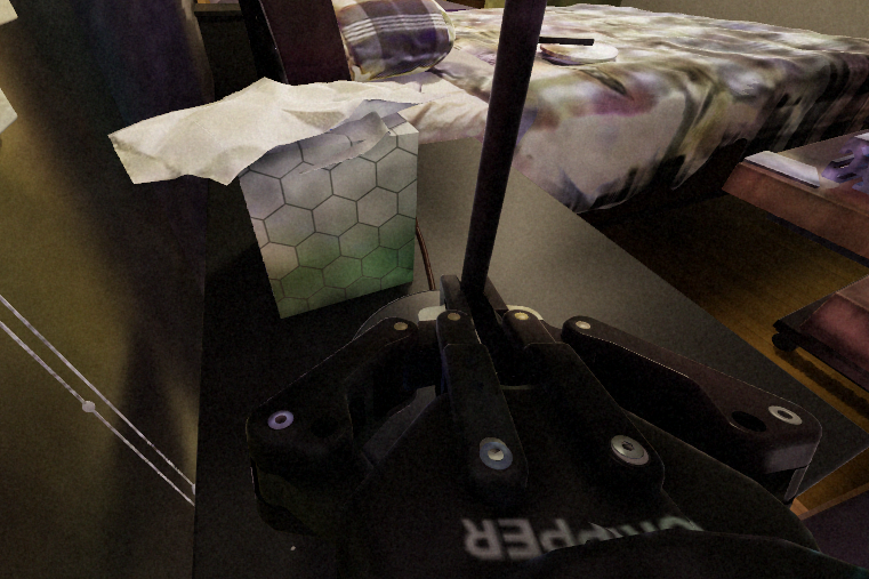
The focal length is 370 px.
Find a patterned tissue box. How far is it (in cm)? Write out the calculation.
Position in the image: (319, 231)
Endpoints: (255, 237), (416, 189)
Apparent size = √((416 - 255)² + (237 - 189)²) = 168 px
True size ≈ 10.8 cm
Depth = focal length × true size / apparent size = 370 × 10.8 / 168 = 23.8 cm
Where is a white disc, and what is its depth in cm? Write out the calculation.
Position in the image: (605, 55)
Endpoints: (543, 52), (617, 52)
Apparent size = 617 - 543 = 74 px
True size ≈ 19.9 cm
Depth = focal length × true size / apparent size = 370 × 19.9 / 74 = 99.5 cm
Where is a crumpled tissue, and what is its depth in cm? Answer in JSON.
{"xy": [227, 127], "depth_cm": 19.3}
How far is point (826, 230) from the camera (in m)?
0.345
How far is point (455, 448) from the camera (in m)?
0.077
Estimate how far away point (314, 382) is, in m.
0.093
